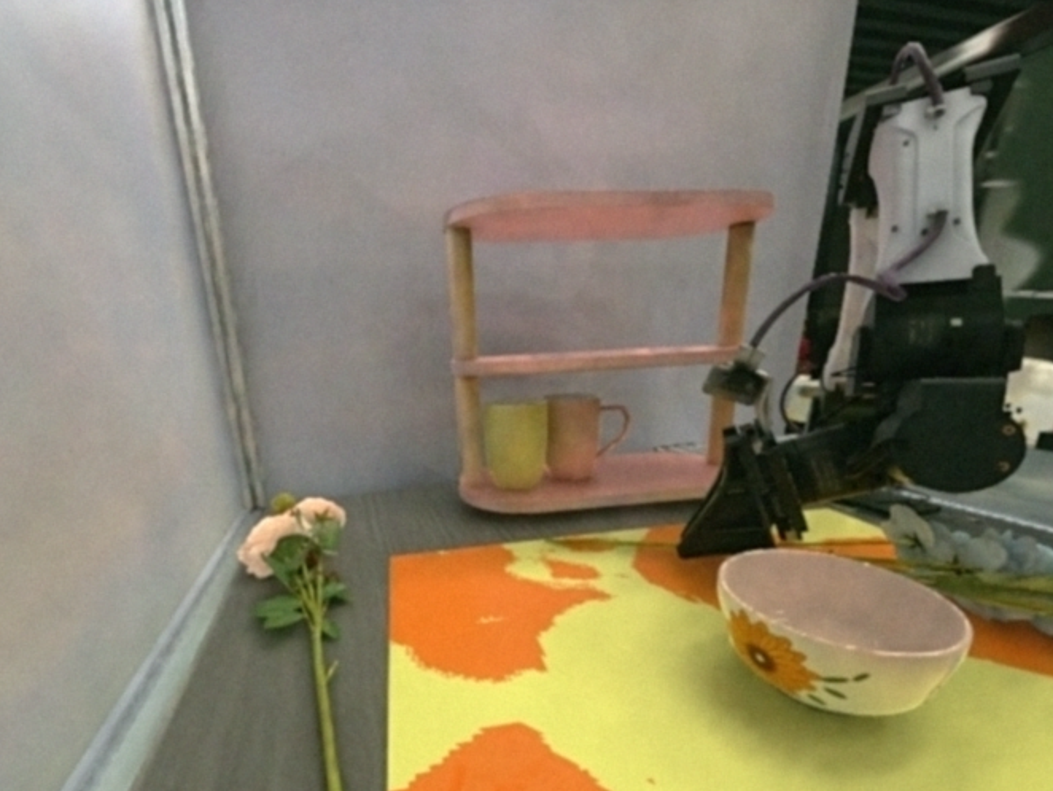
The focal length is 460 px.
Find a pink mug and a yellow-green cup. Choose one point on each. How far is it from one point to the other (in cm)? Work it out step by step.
Pink mug: at (565, 454), depth ≈ 60.6 cm
Yellow-green cup: at (506, 451), depth ≈ 57.2 cm
Gap across the image ≈ 8.0 cm
Depth gap = 60.6 − 57.2 = 3.4 cm
Distance = √(gap across the image² + depth gap²) = √(8.0² + 3.4²) = 8.7 cm
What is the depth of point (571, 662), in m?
0.316
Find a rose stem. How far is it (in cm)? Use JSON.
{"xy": [280, 541], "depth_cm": 45.5}
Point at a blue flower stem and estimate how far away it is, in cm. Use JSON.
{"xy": [1039, 596], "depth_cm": 32.0}
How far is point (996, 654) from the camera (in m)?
0.304
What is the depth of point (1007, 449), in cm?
26.2
